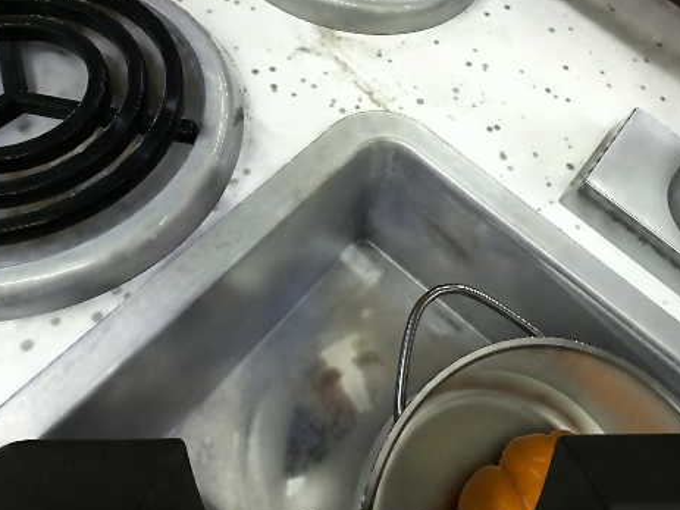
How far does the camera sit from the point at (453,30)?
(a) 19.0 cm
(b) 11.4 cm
a
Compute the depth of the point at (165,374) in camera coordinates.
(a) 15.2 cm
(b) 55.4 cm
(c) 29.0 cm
a
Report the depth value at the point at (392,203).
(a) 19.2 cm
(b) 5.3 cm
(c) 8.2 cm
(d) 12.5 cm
a
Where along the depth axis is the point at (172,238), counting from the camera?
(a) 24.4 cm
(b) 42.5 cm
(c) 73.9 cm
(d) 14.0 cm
d
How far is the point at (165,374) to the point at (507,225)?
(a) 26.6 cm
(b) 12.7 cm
b
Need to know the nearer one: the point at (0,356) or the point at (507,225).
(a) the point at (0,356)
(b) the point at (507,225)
a
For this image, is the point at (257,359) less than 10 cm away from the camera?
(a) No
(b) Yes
a
